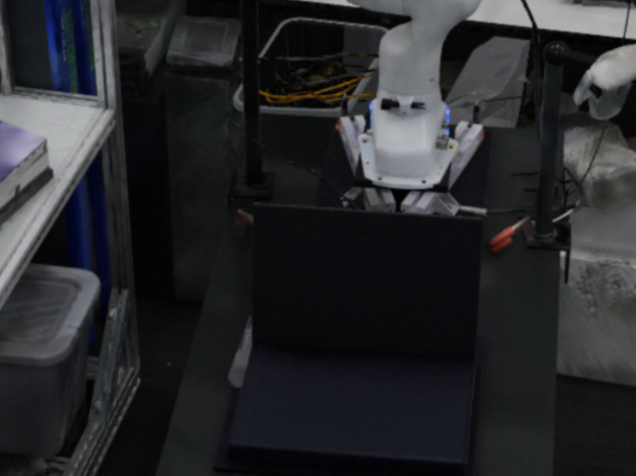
(1) Ranking the dark open case at pixel (387, 370) and the blue box at pixel (34, 66) by distance from the camera, which comes out farther?
Solution: The blue box.
(2) What distance separates the cables at pixel (315, 84) from the camera?
Solution: Approx. 4.45 meters.
(3) Range to point (304, 333)?
Solution: Approx. 3.21 meters.
(4) What is the Euclidean distance between the blue box at pixel (34, 66) and the dark open case at pixel (387, 370)?
Solution: Approx. 1.25 meters.
(5) Can you tell if point (624, 329) is closer to the camera than point (517, 148)?
Solution: No.
(6) Need depth of point (68, 142) from the camera.
Solution: Approx. 3.92 meters.
